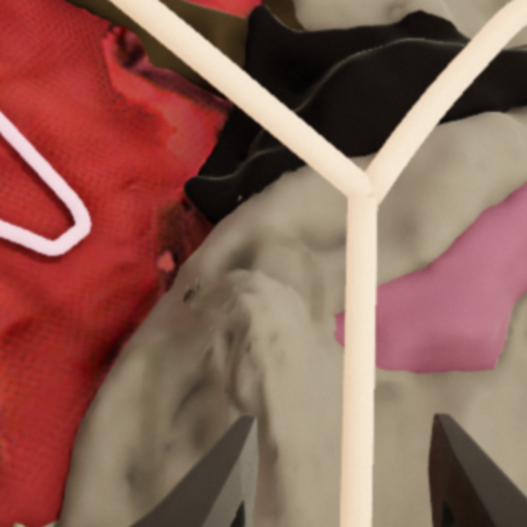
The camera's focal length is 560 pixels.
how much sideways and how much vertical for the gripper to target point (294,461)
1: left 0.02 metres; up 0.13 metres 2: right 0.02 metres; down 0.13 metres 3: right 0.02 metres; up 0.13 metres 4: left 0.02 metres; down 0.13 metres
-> 4
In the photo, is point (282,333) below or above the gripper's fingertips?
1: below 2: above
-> 2
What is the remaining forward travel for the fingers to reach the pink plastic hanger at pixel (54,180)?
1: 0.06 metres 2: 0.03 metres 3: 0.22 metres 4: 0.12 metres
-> 3
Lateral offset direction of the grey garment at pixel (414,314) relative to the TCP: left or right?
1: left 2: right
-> 2
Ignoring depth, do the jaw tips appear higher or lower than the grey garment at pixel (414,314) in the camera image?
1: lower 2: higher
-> 1
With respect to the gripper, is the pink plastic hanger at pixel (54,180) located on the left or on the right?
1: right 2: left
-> 2
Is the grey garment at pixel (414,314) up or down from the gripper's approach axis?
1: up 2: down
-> 2
